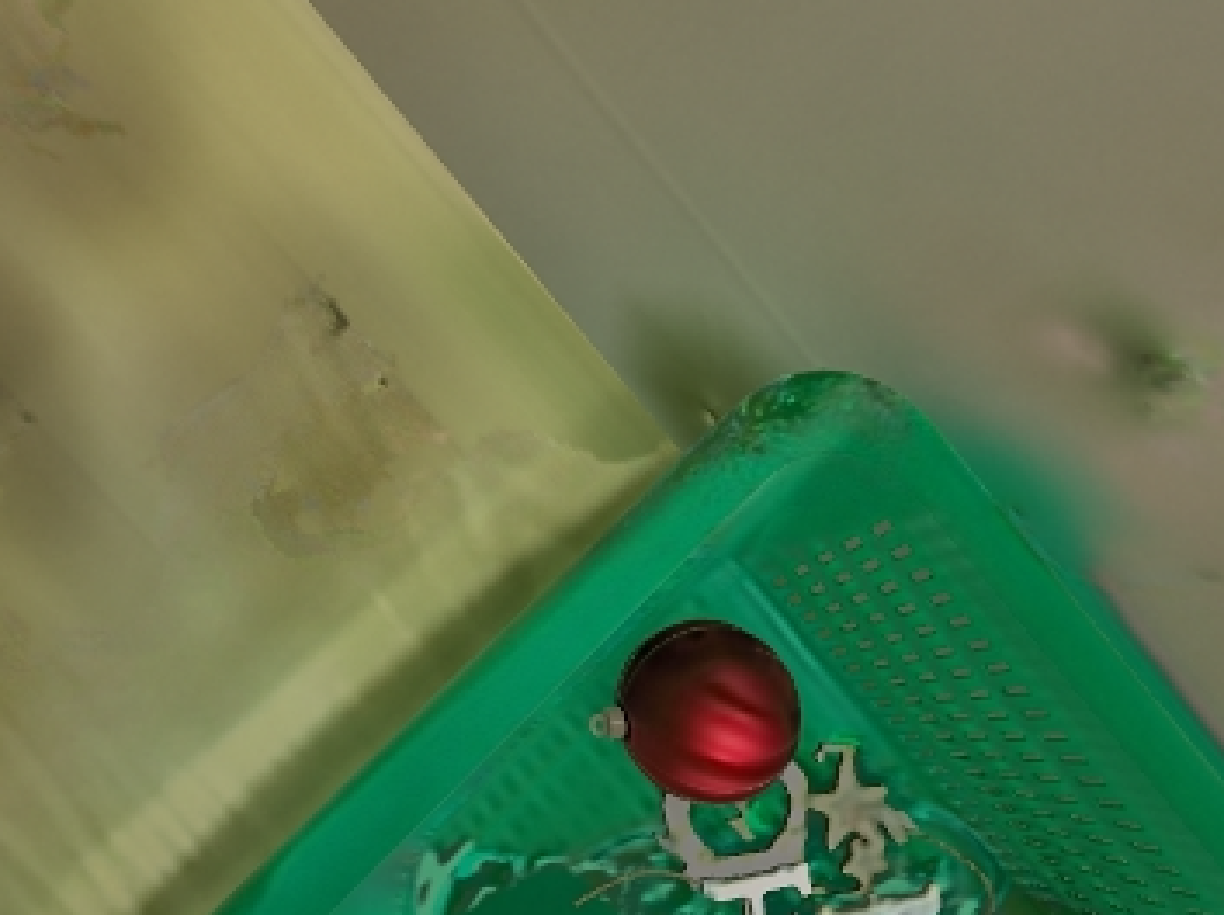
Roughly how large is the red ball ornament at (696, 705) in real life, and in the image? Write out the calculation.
Physical size ≈ 5.3 cm
Opposite edges: (624, 664), (790, 759)
Size in pixels = √((790 - 624)² + (759 - 664)²) = 191 px
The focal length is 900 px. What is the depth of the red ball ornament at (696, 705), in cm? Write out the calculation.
Depth = focal length × physical size / size in pixels = 900 × 5.3 / 191 = 25.0 cm
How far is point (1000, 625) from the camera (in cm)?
23.7
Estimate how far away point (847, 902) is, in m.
0.310
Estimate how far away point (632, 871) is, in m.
0.295
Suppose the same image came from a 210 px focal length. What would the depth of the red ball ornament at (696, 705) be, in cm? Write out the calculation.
Depth = focal length × physical size / size in pixels = 210 × 5.3 / 191 = 5.8 cm
